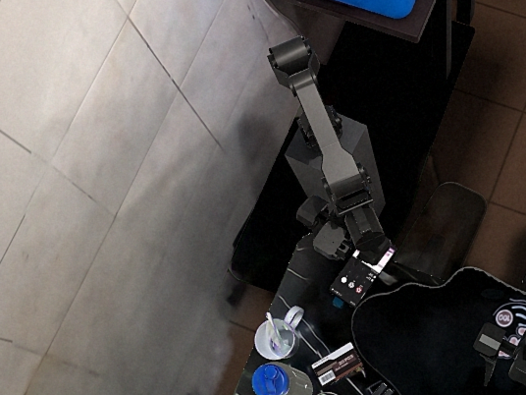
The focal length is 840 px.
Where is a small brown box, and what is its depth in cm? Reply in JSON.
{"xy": [328, 371], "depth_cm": 173.8}
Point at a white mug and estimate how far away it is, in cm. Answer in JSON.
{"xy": [269, 340], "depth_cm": 176.4}
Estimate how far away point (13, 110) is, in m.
1.274
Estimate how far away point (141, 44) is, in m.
1.570
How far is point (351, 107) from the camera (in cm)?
260.3
